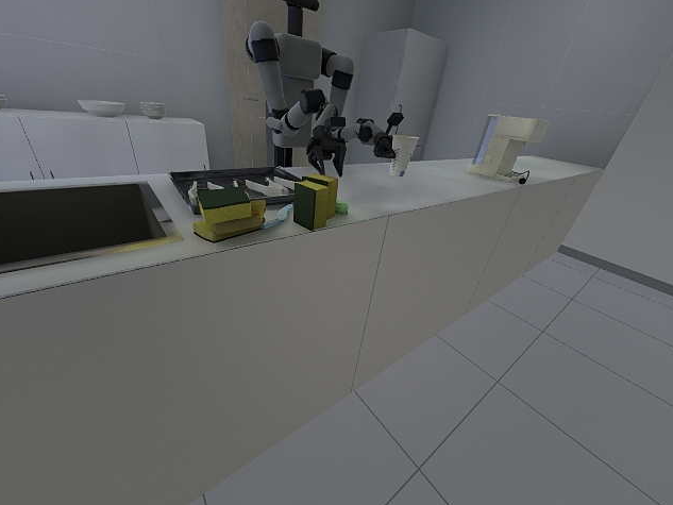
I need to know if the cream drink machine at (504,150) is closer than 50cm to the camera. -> No.
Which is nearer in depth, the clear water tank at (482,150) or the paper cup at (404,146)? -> The paper cup.
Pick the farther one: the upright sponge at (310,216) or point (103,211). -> Point (103,211).
